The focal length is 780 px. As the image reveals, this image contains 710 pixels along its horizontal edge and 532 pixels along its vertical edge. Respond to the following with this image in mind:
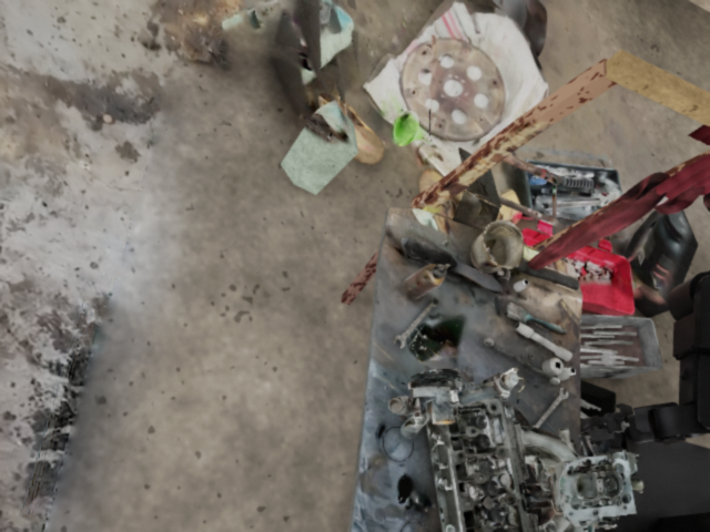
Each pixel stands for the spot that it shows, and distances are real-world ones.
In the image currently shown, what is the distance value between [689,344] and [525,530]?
0.508 meters

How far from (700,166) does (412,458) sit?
77.0 cm

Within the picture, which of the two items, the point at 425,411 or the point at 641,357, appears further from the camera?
the point at 641,357

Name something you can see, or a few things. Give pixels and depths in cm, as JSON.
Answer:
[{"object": "dark grey bar", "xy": [564, 278], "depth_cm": 182.4}, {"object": "brown oil bottle", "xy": [422, 278], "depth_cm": 156.9}, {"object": "grey carburetor", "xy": [594, 484], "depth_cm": 136.6}]

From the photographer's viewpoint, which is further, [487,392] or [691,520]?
[691,520]

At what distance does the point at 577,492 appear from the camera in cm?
134.9

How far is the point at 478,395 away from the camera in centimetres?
136.6

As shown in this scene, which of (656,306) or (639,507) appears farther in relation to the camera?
(656,306)

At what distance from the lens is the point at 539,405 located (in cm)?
168.5

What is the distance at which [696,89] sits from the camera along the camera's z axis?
1.319m

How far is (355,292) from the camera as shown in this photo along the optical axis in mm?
2100

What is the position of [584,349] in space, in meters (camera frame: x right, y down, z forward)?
(0.676, 0.247, 2.291)

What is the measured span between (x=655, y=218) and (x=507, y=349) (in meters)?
1.298

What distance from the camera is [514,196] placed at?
8.318ft

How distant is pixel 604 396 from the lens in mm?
2406

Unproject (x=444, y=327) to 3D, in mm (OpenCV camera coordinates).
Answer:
(190, 131, 1653)

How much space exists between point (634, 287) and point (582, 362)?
1.389 feet

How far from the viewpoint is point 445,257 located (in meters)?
1.679
